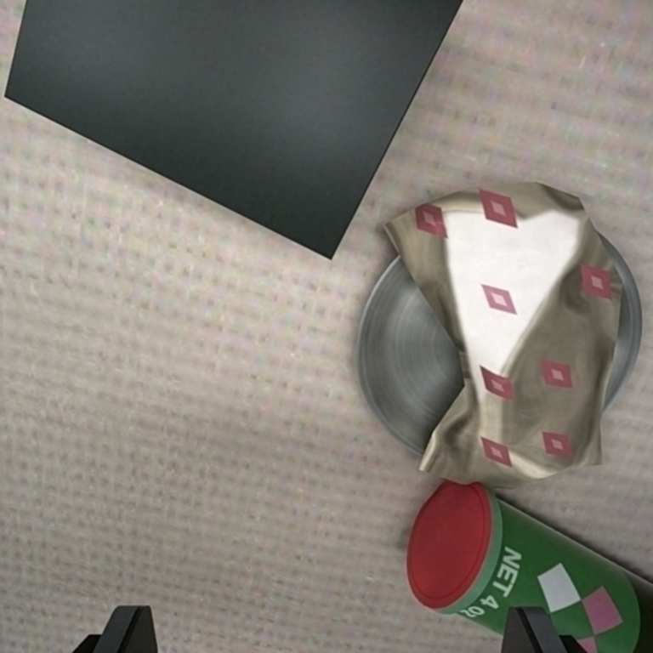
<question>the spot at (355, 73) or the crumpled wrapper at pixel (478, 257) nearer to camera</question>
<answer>The spot at (355, 73)</answer>
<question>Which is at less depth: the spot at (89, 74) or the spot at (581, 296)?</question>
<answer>The spot at (89, 74)</answer>
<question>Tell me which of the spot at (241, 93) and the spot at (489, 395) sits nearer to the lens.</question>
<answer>The spot at (241, 93)</answer>
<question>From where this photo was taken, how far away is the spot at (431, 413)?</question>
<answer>Approximately 25.1 centimeters</answer>
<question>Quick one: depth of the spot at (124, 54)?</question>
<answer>Approximately 12.6 centimeters</answer>
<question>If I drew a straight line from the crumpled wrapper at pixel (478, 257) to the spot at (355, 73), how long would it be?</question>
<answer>Approximately 9.4 centimeters</answer>
